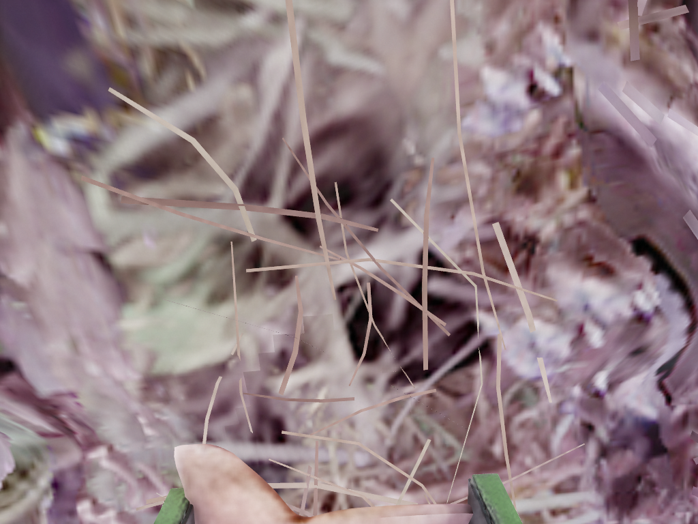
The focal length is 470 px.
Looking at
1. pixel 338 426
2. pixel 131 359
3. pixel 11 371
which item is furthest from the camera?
pixel 338 426

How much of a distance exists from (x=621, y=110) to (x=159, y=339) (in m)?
0.158

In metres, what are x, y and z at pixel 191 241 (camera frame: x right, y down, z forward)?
(-0.050, -0.007, 0.151)

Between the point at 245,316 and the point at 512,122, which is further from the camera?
the point at 245,316

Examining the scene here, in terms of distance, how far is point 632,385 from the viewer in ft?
0.638

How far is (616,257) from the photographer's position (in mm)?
141

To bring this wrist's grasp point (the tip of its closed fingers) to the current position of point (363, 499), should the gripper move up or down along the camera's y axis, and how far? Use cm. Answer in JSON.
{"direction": "down", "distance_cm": 3.3}

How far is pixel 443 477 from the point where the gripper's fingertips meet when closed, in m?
0.078

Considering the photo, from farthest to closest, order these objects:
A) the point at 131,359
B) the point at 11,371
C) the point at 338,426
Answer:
the point at 338,426 → the point at 131,359 → the point at 11,371

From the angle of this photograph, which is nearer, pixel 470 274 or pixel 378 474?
pixel 470 274

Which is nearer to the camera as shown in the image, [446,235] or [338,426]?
[446,235]

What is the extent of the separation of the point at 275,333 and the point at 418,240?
61 millimetres

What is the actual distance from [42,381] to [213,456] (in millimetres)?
59

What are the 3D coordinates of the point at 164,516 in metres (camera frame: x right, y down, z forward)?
(-0.047, 0.065, 0.121)

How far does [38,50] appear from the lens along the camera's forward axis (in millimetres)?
100

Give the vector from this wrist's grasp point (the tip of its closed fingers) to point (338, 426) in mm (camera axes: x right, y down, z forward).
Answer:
(0, -2, 52)

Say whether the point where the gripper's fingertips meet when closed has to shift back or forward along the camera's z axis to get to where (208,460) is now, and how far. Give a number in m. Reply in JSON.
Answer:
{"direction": "back", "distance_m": 0.023}

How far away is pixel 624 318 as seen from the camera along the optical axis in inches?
5.92

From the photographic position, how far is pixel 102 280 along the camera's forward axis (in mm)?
138

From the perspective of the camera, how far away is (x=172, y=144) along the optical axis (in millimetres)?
132

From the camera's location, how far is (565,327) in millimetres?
160

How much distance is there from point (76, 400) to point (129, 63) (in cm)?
10.9

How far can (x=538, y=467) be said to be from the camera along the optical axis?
0.199 m

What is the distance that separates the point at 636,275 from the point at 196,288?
0.138 meters

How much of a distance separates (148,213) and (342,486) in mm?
140

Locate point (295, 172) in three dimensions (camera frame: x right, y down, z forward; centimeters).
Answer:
(-1.8, -3.0, 15.9)

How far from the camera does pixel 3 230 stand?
0.381 ft
